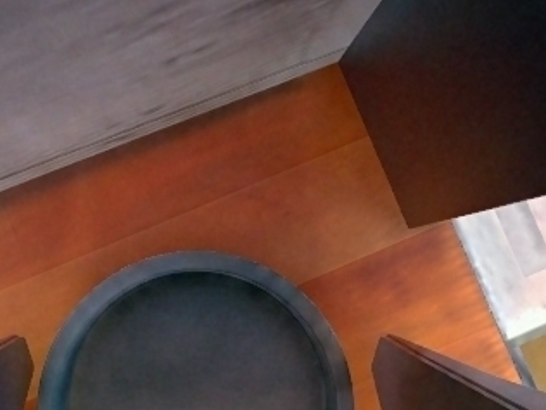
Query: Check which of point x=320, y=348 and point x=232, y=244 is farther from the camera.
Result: point x=232, y=244
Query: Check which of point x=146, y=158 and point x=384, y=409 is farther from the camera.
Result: point x=146, y=158
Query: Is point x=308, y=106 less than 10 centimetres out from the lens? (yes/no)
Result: no
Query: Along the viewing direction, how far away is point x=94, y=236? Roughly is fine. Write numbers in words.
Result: fifteen centimetres
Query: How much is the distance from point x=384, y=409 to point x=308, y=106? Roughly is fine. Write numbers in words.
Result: eight centimetres
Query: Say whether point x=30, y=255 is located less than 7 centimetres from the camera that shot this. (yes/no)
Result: no
